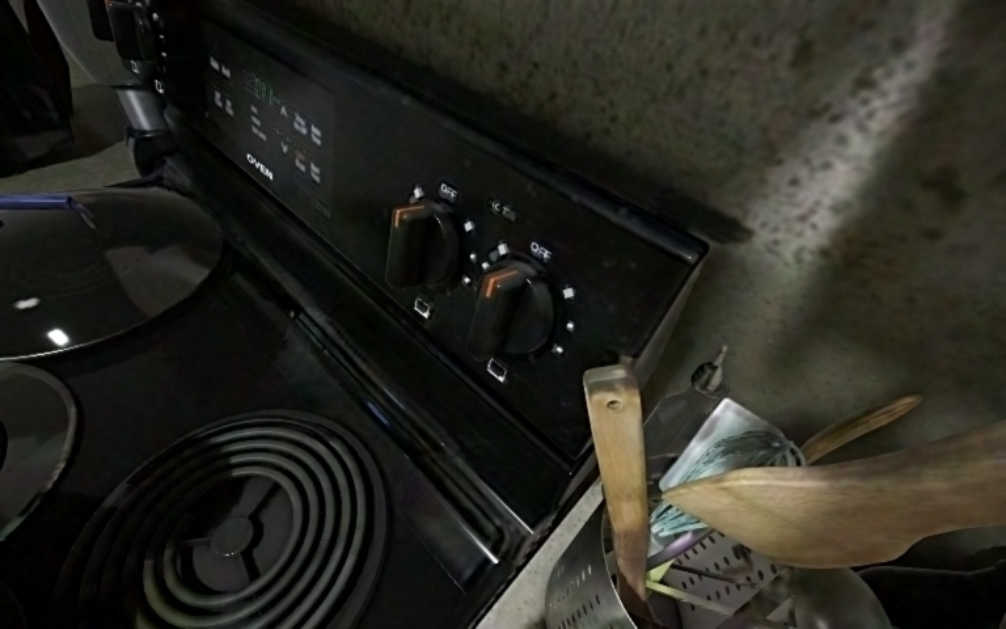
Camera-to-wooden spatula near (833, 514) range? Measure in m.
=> about 0.120 m
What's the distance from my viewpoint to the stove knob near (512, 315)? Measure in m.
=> about 0.223 m
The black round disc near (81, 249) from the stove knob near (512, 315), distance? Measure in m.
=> about 0.518 m
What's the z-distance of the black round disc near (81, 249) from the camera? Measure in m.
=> about 0.456 m
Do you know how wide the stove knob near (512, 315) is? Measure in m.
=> about 0.041 m
